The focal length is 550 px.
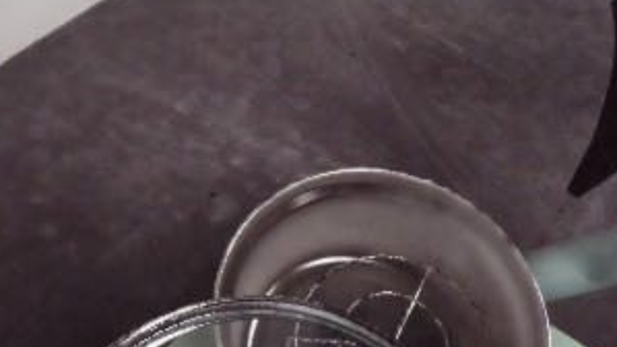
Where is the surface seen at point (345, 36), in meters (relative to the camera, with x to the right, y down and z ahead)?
(0.040, -0.151, 0.598)

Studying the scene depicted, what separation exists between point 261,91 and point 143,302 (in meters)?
0.23

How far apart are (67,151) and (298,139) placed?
211 millimetres

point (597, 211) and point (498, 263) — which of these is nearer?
point (498, 263)

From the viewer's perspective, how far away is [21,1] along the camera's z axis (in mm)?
542

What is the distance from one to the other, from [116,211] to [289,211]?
20.4 cm

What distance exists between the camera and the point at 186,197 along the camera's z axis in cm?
46.3

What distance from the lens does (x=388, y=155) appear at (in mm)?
501

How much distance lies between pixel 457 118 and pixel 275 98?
0.577 ft

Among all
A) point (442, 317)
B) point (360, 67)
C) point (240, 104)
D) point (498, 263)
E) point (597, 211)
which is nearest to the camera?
point (498, 263)

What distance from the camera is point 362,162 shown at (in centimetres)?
49.5

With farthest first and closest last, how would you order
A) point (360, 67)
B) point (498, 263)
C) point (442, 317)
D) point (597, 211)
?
point (360, 67) > point (597, 211) > point (442, 317) > point (498, 263)

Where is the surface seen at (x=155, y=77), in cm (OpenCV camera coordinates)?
(-15.6, -9.8, 54.6)

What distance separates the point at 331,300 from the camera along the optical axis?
0.36m

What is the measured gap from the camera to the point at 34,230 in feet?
1.43

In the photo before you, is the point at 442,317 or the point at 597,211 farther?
the point at 597,211

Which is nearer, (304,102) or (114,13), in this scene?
(304,102)

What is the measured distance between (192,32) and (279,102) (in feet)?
0.47

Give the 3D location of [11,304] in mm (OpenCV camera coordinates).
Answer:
(-220, 97, 399)

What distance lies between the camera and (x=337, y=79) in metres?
0.56

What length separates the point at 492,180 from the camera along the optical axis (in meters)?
0.49

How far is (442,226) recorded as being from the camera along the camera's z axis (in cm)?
32.0

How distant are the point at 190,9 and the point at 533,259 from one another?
1.522 feet
